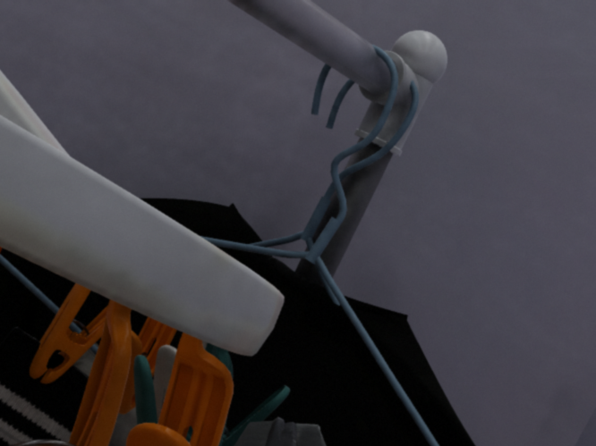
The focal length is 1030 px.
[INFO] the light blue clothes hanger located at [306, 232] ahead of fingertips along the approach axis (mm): 296
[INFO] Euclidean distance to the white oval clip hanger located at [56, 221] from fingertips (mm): 43
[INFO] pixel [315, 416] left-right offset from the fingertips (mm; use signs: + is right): 5
